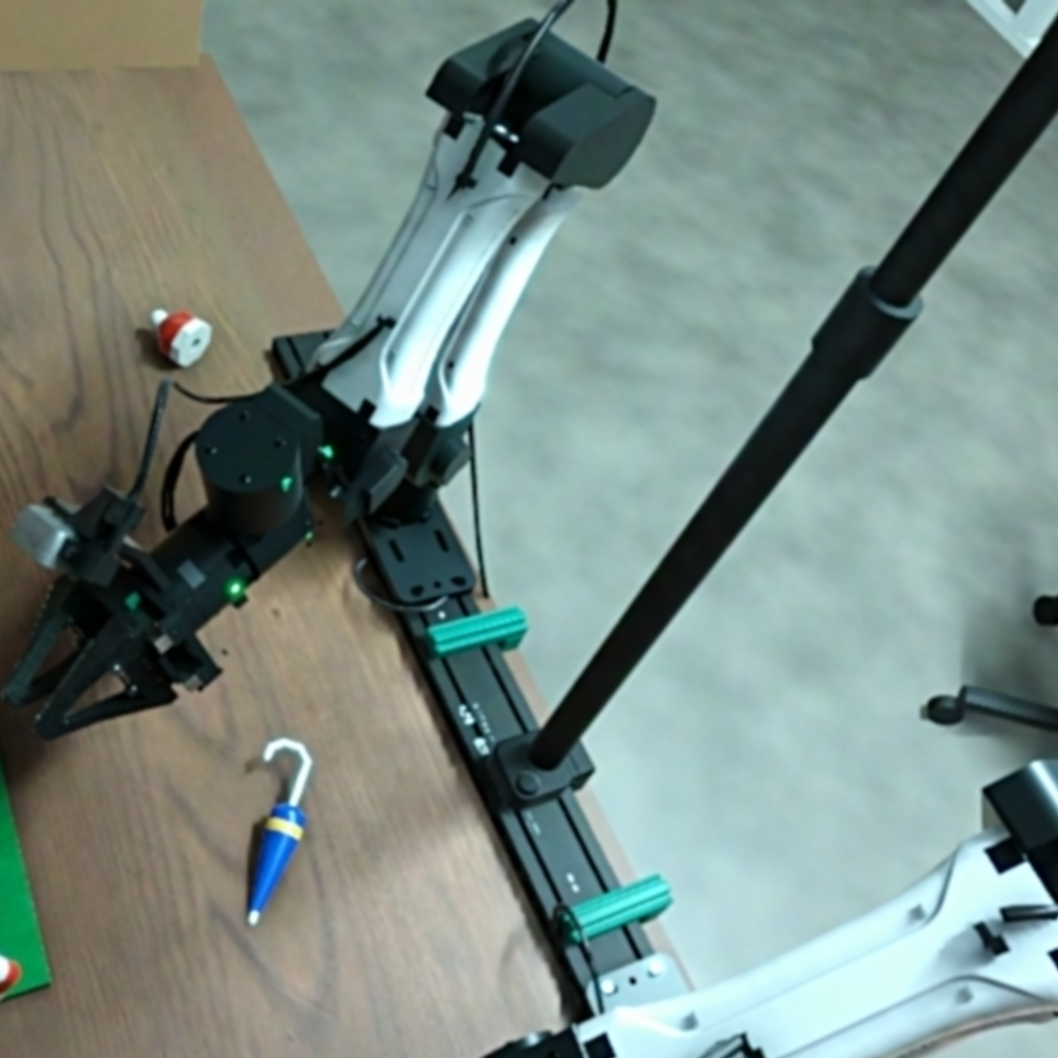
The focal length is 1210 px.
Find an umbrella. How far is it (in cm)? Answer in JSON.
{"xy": [283, 845], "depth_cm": 80.7}
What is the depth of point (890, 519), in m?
2.253
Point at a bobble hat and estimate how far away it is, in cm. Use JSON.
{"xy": [191, 339], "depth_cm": 104.2}
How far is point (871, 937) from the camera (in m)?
0.446
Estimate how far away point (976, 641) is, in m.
2.124
